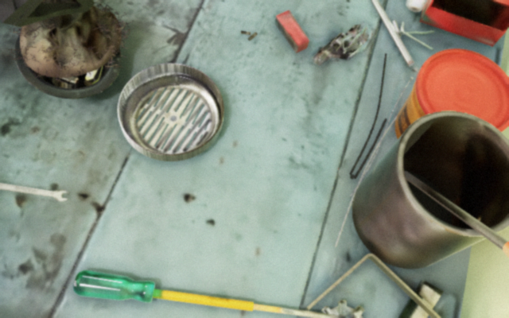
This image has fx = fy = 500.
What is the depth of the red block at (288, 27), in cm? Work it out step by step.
Actual size ≈ 5.5 cm
Endpoints: (279, 13), (303, 49)
Apparent size = sqrt((303 - 279)^2 + (49 - 13)^2) = 43 px
Depth = focal length * actual size / apparent size = 500 * 5.5 / 43 = 64.0 cm
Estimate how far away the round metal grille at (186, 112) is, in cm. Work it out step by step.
Actual size ≈ 11.9 cm
Endpoints: (117, 112), (224, 112)
Apparent size = 224 - 117 = 107 px
Depth = focal length * actual size / apparent size = 500 * 11.9 / 107 = 55.6 cm
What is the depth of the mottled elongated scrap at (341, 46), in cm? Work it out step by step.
Actual size ≈ 3.3 cm
Endpoints: (336, 36), (349, 59)
Apparent size = sqrt((349 - 336)^2 + (59 - 36)^2) = 26 px
Depth = focal length * actual size / apparent size = 500 * 3.3 / 26 = 63.5 cm
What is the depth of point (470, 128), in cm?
47.1
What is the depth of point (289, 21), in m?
0.633
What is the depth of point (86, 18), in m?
0.535
